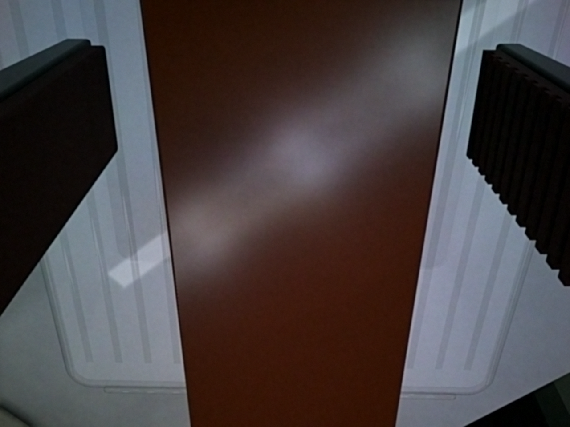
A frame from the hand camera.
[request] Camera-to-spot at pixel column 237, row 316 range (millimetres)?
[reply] 115mm
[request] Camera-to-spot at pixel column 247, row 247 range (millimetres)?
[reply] 106mm
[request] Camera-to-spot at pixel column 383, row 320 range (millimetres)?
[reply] 115mm
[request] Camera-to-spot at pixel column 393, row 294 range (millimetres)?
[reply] 112mm
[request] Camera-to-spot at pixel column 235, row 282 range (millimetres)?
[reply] 110mm
